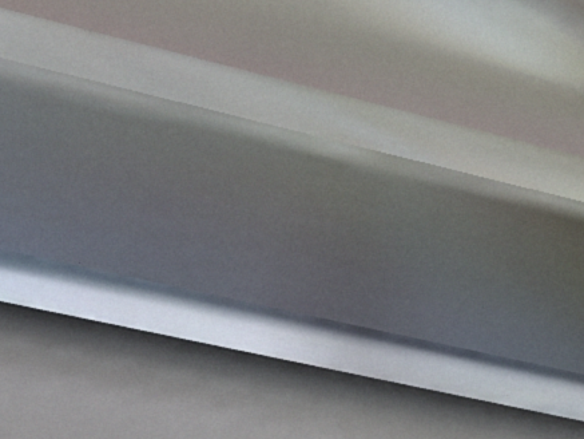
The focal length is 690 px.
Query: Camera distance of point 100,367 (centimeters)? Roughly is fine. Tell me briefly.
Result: It's roughly 10 cm from the lens.
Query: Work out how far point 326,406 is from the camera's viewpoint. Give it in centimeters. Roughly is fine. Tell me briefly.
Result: The depth is 10 cm.
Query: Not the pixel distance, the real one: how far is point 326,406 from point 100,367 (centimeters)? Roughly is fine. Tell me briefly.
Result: roughly 3 cm
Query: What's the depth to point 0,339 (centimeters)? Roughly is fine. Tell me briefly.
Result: 11 cm or so.
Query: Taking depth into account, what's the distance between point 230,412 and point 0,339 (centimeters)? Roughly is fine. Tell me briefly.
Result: My estimate is 3 cm.
